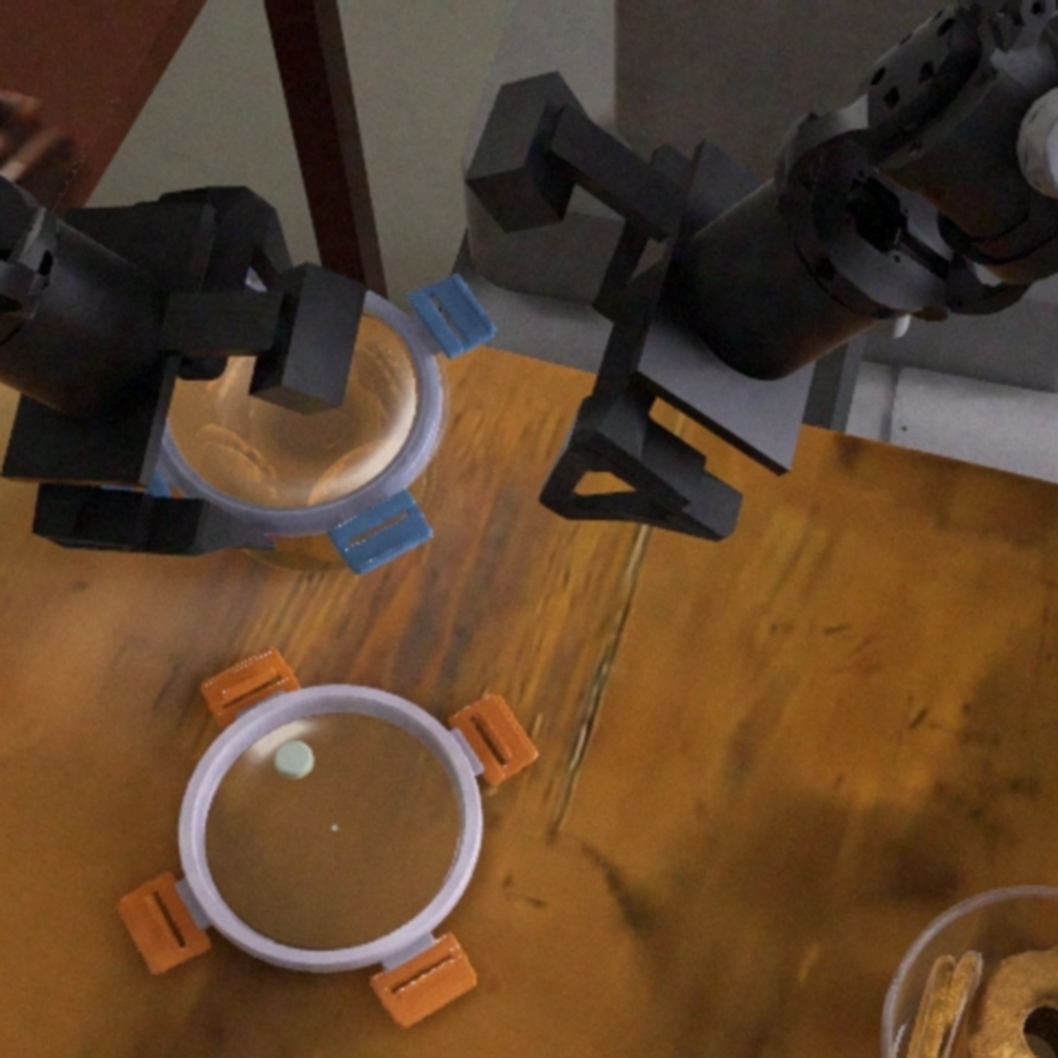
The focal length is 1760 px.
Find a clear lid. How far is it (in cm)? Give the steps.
Pixel: (300, 836)
Opposite edges: (297, 970), (359, 686)
Span in the image = √((359 − 297)² + (970 − 686)²) = 291 px
Real span ≈ 11.9 cm
Distance from the camera = focal length × real span ÷ span in the image = 1760 × 11.9 ÷ 291 = 72.0 cm
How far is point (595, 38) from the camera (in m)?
1.23
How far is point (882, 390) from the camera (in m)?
1.29
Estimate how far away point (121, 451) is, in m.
0.60
